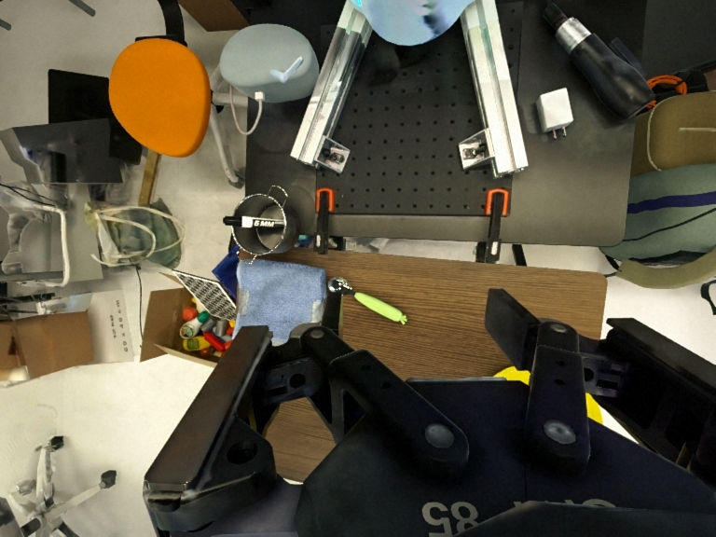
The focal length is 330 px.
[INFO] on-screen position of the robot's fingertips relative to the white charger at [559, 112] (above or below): below
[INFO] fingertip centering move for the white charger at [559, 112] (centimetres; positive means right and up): +26, +12
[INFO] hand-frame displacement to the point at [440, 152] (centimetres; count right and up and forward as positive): +10, +7, +38
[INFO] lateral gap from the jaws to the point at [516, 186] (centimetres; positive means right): +22
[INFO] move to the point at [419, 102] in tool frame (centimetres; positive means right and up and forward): +7, +14, +41
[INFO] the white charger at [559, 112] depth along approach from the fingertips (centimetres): 35
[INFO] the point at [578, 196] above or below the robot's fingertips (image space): above
